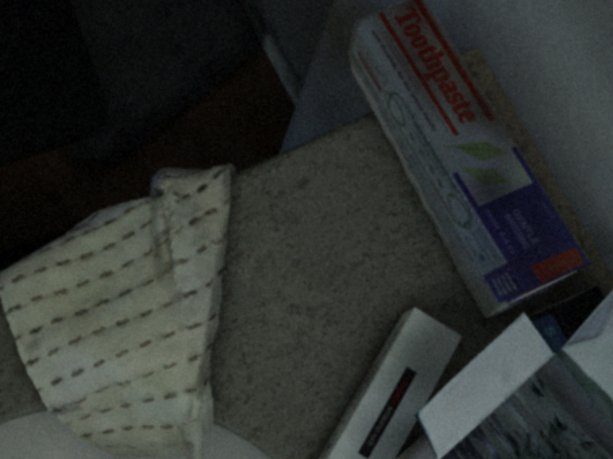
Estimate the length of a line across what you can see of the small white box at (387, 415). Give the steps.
Actual size ≈ 5.1 cm
Opposite edges: (351, 395), (411, 429)
Apparent size = √((411 - 351)² + (429 - 395)²) = 69 px
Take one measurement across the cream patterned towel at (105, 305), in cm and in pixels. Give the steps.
Actual size ≈ 16.7 cm
Opposite edges: (0, 296), (218, 316)
Apparent size = √((218 - 0)² + (316 - 296)²) = 219 px
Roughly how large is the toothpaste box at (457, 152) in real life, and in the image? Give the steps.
Actual size ≈ 22.8 cm
Opposite edges: (375, 12), (540, 293)
Apparent size = √((540 - 375)² + (293 - 12)²) = 326 px
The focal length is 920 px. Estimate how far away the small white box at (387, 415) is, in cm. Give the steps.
Distance = focal length × actual size / apparent size = 920 × 5.1 / 69 = 68.0 cm
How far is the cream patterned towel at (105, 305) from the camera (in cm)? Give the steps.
Distance = focal length × actual size / apparent size = 920 × 16.7 / 219 = 70.2 cm
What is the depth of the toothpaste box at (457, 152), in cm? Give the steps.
Distance = focal length × actual size / apparent size = 920 × 22.8 / 326 = 64.3 cm
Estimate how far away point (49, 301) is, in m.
0.69
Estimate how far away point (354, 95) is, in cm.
96.5
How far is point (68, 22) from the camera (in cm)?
80.1
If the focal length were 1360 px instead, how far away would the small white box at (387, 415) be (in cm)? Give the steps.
Distance = focal length × actual size / apparent size = 1360 × 5.1 / 69 = 100.5 cm
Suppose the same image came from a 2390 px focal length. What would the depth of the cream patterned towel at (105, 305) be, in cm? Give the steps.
Distance = focal length × actual size / apparent size = 2390 × 16.7 / 219 = 182.3 cm
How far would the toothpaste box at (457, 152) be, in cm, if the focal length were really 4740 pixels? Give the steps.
Distance = focal length × actual size / apparent size = 4740 × 22.8 / 326 = 331.5 cm
